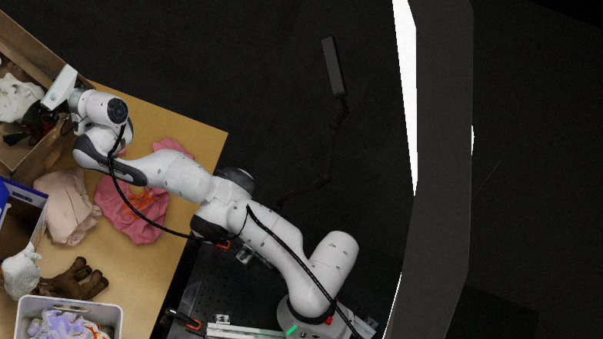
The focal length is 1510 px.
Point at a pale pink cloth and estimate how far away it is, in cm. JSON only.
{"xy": [78, 209], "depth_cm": 440.1}
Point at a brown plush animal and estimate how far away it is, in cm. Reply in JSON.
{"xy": [72, 287], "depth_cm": 433.7}
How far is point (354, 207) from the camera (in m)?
5.428
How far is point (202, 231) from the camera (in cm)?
400.1
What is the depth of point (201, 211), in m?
4.013
